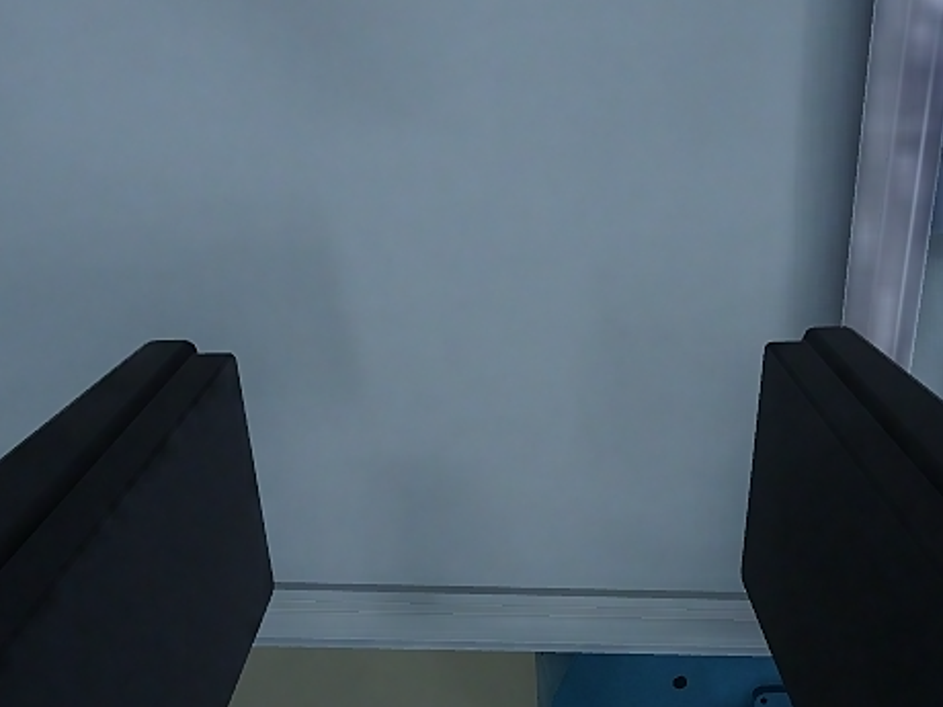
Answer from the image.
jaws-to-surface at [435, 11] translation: left by 0.008 m, up by 0.034 m, forward by 0.052 m
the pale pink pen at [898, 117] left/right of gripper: right
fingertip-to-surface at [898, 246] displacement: right by 0.047 m, up by 0.009 m, forward by 0.039 m
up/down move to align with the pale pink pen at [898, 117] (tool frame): up by 0.023 m
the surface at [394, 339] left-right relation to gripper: left
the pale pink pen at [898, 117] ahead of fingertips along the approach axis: 0.042 m
